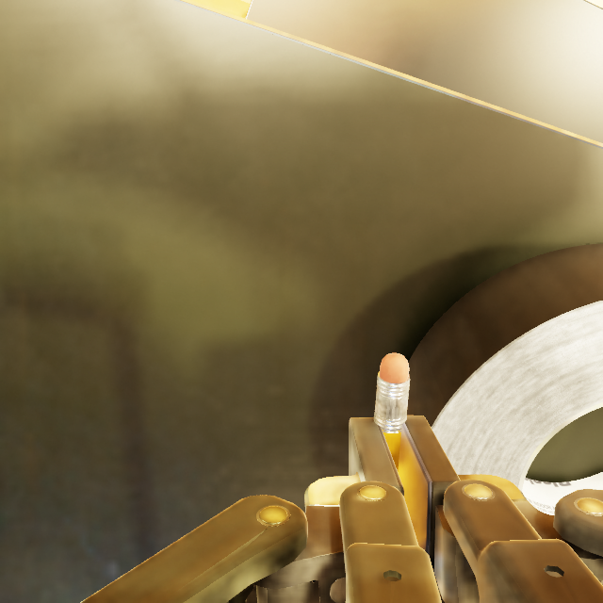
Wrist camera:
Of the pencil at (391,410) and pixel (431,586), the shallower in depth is pixel (431,586).
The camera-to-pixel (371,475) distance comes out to 13.4 cm.
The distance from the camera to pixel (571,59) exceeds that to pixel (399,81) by 27.6 cm.
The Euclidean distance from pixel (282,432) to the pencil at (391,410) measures 14.0 cm.
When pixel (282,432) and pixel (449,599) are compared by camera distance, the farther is pixel (282,432).
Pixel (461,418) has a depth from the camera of 23.2 cm.
